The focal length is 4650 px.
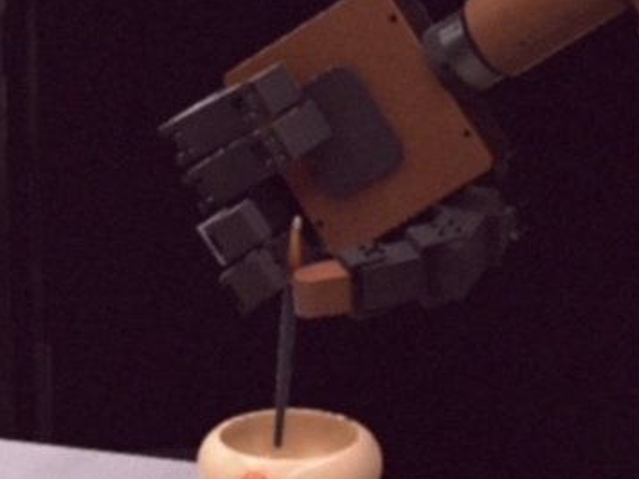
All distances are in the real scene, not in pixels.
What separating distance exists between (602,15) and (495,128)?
11.0 centimetres

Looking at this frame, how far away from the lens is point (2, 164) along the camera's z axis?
3299 mm

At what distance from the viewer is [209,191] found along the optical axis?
2658 millimetres

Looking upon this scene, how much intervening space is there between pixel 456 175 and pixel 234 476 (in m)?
0.212

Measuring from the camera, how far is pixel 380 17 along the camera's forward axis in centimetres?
263.1

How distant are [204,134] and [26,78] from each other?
73.1 centimetres

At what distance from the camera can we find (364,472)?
2.631 metres

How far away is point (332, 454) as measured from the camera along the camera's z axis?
8.609ft

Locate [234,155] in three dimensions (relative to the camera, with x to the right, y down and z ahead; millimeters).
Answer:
(-48, -47, 2636)

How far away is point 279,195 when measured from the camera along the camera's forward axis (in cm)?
270.4

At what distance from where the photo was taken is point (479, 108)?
2651 millimetres

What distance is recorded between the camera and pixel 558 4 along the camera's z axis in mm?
2580

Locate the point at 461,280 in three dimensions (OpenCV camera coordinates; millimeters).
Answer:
(80, 23, 2611)

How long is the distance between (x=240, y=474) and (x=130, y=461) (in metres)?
0.276

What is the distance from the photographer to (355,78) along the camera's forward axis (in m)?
2.644

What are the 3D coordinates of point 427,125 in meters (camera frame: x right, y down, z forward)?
(0.061, -0.065, 2.639)
